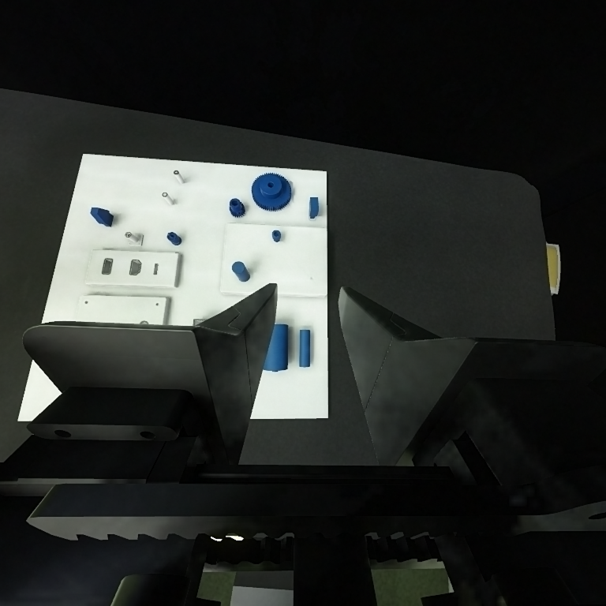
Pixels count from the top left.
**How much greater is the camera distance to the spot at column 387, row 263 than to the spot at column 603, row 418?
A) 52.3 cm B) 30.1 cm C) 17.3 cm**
B

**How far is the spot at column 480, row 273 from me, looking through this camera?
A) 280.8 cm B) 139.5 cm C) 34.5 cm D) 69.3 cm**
C

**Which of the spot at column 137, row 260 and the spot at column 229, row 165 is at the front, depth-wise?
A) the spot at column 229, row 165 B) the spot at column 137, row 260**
B

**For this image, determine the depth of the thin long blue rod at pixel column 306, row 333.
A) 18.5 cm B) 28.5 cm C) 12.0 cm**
B

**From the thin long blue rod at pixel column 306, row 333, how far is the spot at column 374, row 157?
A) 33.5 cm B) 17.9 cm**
A

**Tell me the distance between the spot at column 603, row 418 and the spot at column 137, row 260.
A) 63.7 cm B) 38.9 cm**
B

